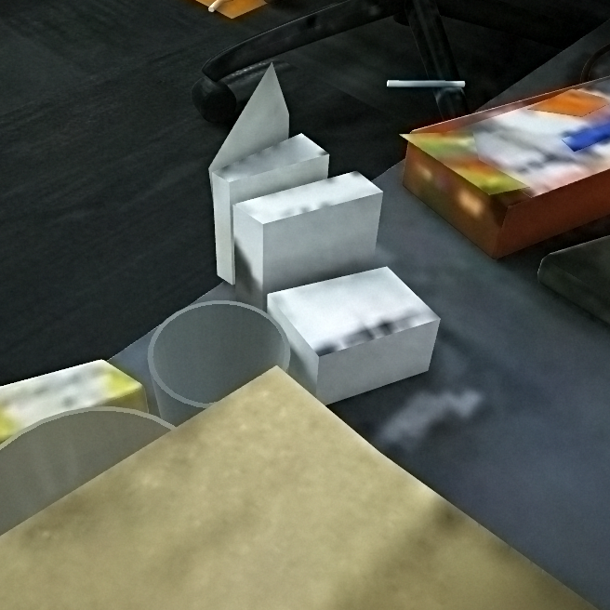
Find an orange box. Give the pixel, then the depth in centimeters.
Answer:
(533, 163), 63.6 centimeters

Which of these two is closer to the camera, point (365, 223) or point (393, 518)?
point (393, 518)

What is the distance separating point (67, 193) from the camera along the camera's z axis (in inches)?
36.08

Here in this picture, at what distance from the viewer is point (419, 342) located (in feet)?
1.725

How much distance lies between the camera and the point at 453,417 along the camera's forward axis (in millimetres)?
529

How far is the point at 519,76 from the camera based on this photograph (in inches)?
45.65

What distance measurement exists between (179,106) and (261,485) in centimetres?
80.4

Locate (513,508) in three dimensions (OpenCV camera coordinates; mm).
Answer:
(131, 127, 483)

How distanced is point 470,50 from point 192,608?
108.4 cm

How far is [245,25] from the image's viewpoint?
4.037 ft

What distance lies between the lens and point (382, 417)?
1.726 ft

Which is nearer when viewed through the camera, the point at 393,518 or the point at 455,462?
the point at 393,518

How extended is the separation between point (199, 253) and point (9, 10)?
0.656 metres

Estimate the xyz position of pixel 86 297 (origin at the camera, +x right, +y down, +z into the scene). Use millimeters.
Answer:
(-225, -8, 802)

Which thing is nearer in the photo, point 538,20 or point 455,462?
point 455,462

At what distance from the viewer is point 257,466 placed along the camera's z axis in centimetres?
35.9

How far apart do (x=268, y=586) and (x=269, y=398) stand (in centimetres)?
9.5

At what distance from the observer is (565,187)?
619 mm
